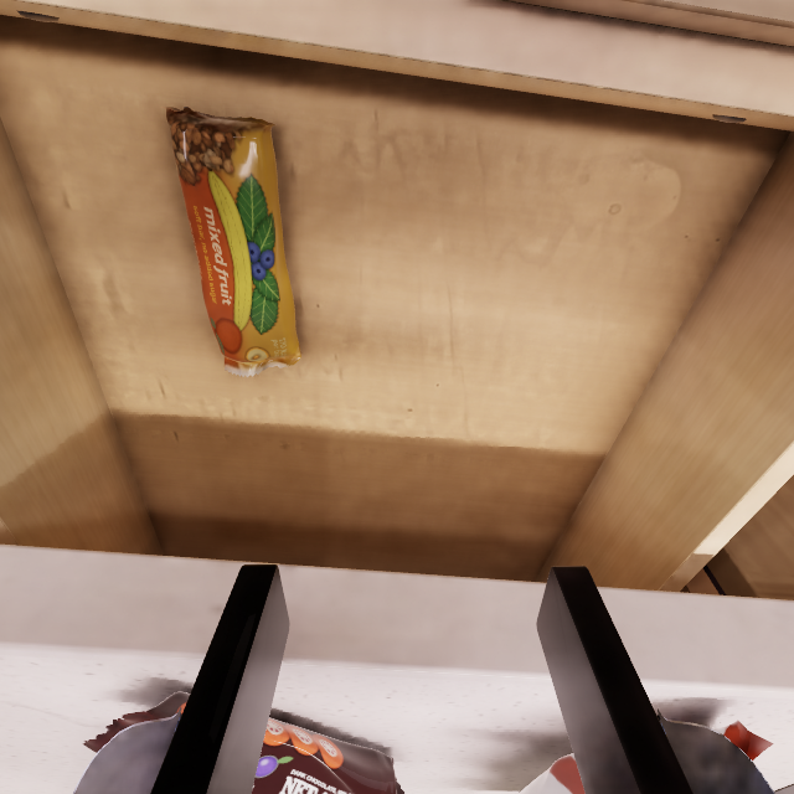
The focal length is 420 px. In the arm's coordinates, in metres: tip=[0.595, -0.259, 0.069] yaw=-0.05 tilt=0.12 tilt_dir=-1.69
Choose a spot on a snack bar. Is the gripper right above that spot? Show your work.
Snack bar: pixel (233, 236)
Where the gripper would land: (406, 292)
Offset right in the picture ≈ -0.076 m
Offset up in the picture ≈ 0.036 m
Picture right, in the arm's axes = (cos(yaw), sin(yaw)) = (cos(-0.05), sin(-0.05)) = (0.999, -0.050)
Picture up, in the arm's axes = (-sin(yaw), cos(yaw)) = (0.050, 0.999)
Move = offset right × picture right + offset up × picture up = -0.076 × (0.999, -0.050) + 0.036 × (0.050, 0.999) = (-0.074, 0.040) m
Target = tip + move = (0.595, -0.259) + (-0.074, 0.040) = (0.521, -0.219) m
Length of the move = √((-0.074)² + 0.040²) = 0.084 m
Lined up (within 0.02 m)? 0.084 ≥ 0.02, so no
